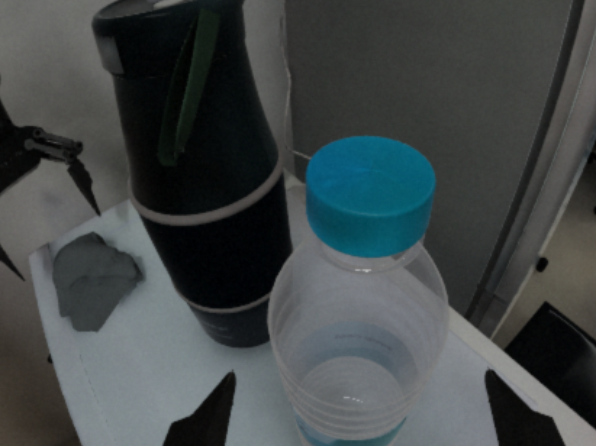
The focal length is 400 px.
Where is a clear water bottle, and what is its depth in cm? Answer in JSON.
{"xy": [373, 364], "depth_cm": 11.0}
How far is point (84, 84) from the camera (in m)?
0.599
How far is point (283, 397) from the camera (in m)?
0.278
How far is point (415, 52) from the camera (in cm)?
54.3
